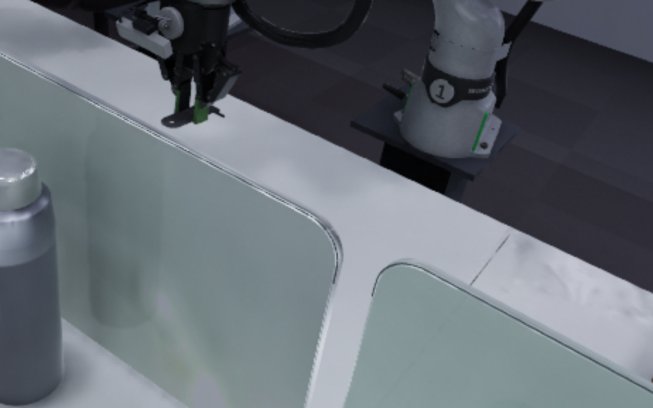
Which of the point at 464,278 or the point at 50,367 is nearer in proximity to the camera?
the point at 50,367

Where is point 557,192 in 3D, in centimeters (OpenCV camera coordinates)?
(84.7, -4.3, 264.2)

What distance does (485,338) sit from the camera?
1.586ft

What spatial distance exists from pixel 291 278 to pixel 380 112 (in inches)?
31.51

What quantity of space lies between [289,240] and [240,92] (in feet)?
7.87

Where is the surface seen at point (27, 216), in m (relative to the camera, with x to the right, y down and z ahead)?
(-0.248, 0.010, 0.589)

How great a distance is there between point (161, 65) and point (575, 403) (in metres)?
0.72

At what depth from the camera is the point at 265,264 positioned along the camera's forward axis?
568mm

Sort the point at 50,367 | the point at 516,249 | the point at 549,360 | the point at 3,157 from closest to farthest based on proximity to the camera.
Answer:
the point at 549,360 → the point at 3,157 → the point at 50,367 → the point at 516,249

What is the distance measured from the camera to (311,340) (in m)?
0.58

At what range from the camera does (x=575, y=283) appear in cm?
102.3

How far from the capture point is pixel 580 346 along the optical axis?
0.45 meters

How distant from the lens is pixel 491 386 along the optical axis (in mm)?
499

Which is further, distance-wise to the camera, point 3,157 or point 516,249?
point 516,249

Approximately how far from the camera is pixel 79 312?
76.2cm

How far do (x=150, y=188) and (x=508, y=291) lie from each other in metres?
0.56

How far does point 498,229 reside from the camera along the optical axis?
109.9 cm
